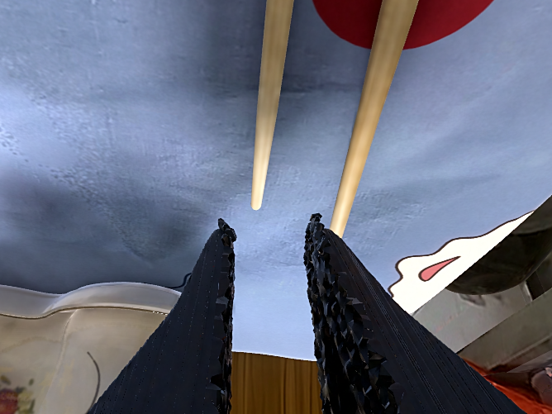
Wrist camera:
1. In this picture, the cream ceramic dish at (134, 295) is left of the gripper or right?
The answer is left.
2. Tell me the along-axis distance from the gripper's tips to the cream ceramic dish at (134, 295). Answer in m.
Roughly 0.054 meters ahead of the tips.
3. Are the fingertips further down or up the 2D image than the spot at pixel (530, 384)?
The fingertips are further up in the 2D image.
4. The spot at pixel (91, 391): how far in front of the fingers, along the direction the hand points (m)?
0.012 meters ahead.
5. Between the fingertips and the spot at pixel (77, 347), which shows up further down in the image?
In the image, the spot at pixel (77, 347) appears further down.
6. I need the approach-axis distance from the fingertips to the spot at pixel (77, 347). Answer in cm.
About 3.3 centimeters, forward only.
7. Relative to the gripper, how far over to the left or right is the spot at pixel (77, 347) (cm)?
8.1 centimeters to the left or so.
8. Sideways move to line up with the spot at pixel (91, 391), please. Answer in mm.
It comes to 69 millimeters to the left.
